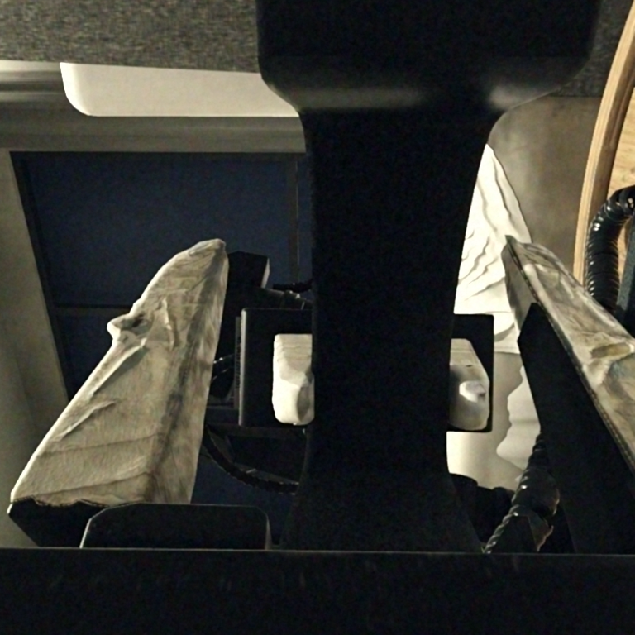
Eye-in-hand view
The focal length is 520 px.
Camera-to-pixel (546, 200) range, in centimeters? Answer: 60.3 centimeters
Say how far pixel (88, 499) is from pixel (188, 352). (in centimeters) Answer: 3.0 centimeters
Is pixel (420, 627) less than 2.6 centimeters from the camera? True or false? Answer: false
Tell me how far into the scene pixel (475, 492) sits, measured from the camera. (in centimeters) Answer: 59.2 centimeters
